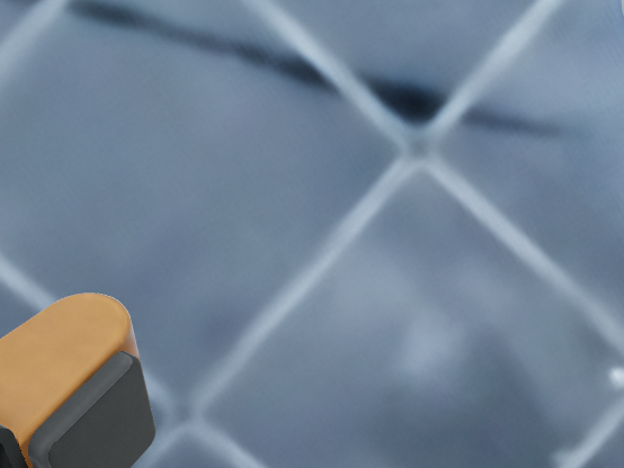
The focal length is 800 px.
What distance is the point at (99, 368) from the camera at?
[a] 3.8 cm [b] 2.2 cm [c] 12.0 cm [d] 6.8 cm
Answer:
c
From the camera, how far is the point at (125, 351)?
[a] 20.8 cm [b] 35.1 cm [c] 12.4 cm
Answer:
c
How far off is the point at (68, 316) from the point at (125, 351)?
[a] 1.1 cm [b] 4.5 cm [c] 2.3 cm [d] 8.9 cm
Answer:
a
Is the gap between the camera and the point at (34, 393) smaller than 18 cm?
[a] Yes [b] No
Answer:
a
I want to know how far the point at (73, 406) is from the camera.
[a] 3.6 cm [b] 6.4 cm [c] 2.0 cm [d] 11.4 cm
Answer:
d
What's the distance to the point at (68, 316) from the camera position?
[a] 25.8 cm [b] 12.6 cm [c] 3.0 cm [d] 6.2 cm
Answer:
b
